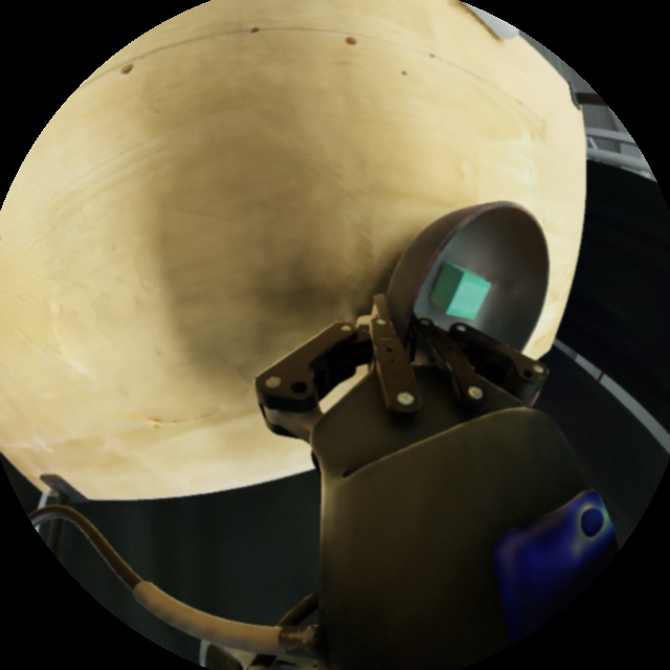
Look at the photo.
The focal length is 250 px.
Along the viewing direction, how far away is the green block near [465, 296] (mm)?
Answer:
That's 176 millimeters.
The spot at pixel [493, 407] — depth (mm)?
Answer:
About 74 millimeters from the camera.
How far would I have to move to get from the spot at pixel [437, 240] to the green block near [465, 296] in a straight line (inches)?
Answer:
Best guess: 3 inches.
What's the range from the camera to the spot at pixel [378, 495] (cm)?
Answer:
The camera is 4 centimeters from the spot at pixel [378, 495].
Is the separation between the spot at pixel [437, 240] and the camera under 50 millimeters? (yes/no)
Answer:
no
